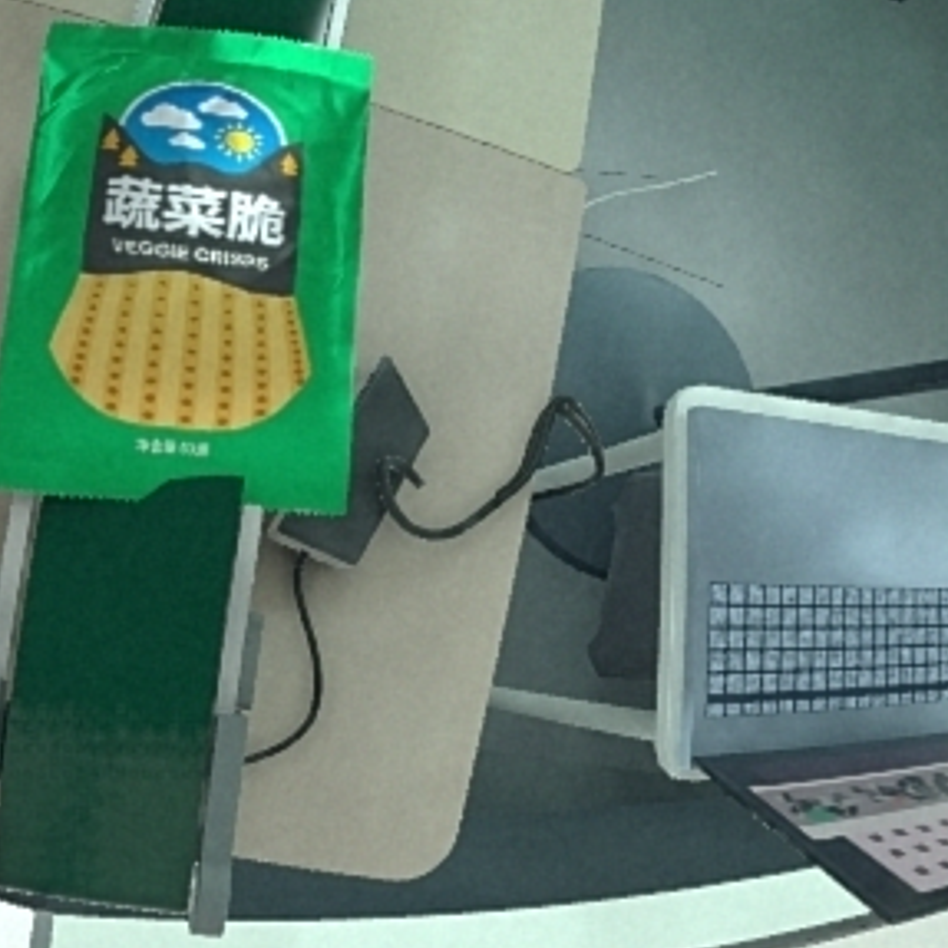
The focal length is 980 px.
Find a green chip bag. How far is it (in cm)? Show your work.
Pixel: (216, 249)
Endpoints: (13, 253), (359, 278)
Size in pixels = √((359 - 13)² + (278 - 253)²) = 347 px
Real size ≈ 14.5 cm
Distance = focal length × real size / size in pixels = 980 × 14.5 / 347 = 41.0 cm
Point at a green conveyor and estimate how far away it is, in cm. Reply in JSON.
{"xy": [143, 688], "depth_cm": 36.4}
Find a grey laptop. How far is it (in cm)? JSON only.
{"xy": [840, 744], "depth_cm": 73.9}
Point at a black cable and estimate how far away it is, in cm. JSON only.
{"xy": [592, 440], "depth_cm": 54.4}
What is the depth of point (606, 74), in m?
1.57
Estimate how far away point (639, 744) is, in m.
1.35
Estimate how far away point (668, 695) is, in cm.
72.3
